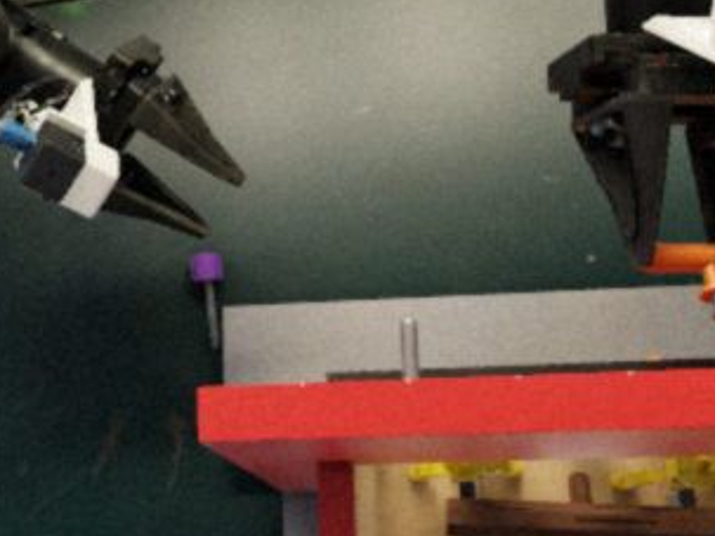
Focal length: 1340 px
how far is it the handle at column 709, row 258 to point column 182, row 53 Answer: About 47.9 centimeters.
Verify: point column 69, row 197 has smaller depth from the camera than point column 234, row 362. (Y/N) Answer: Y.
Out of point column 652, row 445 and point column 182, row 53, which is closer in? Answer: Point column 652, row 445.
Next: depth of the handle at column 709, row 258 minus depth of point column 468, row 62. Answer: About -33.1 centimeters.
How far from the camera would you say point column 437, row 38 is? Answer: About 96.9 centimeters.
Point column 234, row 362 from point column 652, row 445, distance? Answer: About 33.9 centimeters.
